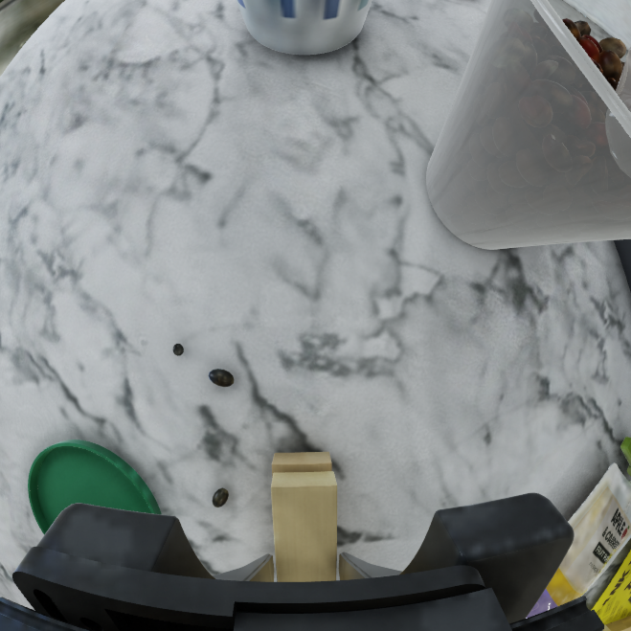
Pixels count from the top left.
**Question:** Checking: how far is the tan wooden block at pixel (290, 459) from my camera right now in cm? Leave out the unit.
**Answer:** 14.7

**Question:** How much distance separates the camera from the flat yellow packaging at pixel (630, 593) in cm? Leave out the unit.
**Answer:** 15.8

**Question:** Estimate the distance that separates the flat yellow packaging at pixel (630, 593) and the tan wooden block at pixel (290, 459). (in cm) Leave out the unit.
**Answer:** 32.4

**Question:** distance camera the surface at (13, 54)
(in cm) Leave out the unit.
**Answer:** 89.3

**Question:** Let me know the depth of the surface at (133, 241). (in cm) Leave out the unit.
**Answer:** 15.7

